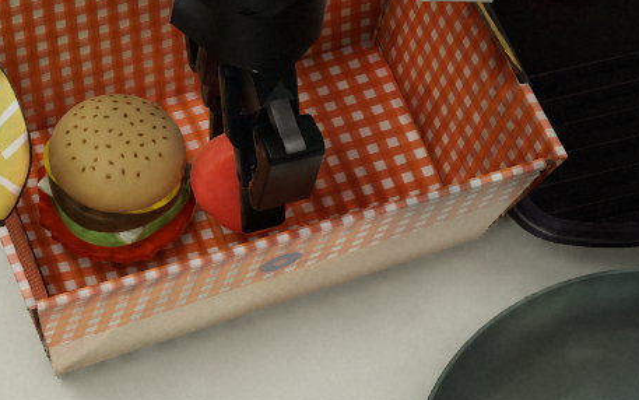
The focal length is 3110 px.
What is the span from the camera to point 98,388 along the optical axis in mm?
1491

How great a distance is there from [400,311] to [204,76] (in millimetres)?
159

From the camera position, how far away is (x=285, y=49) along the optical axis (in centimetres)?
139.3

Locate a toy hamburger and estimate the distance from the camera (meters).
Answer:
(98, 179), 1.473 meters

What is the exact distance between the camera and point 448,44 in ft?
5.034

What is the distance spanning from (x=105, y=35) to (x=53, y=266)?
0.388 ft

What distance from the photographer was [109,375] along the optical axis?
1.495m

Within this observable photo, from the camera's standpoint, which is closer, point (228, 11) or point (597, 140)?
point (228, 11)

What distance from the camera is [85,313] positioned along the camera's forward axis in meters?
1.424

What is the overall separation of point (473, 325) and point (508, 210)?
59 mm

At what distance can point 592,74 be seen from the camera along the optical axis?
1609 millimetres

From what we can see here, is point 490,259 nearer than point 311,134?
No

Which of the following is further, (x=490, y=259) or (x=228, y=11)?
(x=490, y=259)

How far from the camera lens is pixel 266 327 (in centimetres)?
151.6

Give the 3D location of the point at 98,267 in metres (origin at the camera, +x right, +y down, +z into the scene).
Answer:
(-0.107, 0.033, 1.513)

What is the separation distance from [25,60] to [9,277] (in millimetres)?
106

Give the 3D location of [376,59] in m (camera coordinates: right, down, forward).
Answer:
(0.029, -0.072, 1.594)

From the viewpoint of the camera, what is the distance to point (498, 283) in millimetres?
1538
